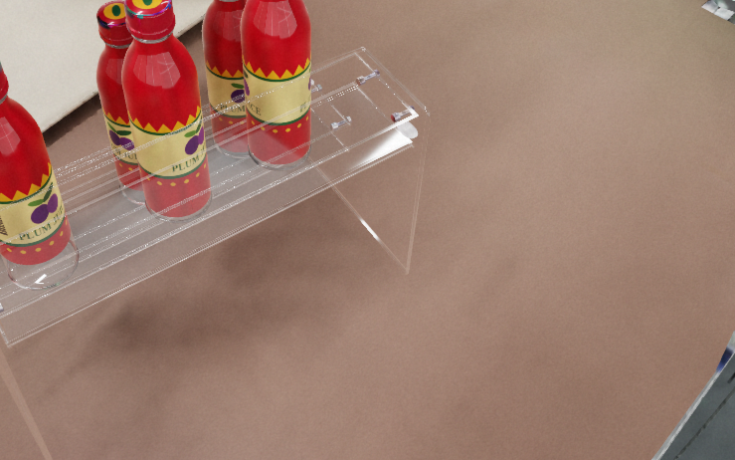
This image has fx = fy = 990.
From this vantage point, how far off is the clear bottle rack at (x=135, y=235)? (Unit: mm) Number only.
622
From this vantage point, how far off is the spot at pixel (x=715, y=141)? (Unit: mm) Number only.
906
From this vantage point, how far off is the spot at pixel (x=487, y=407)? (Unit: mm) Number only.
731
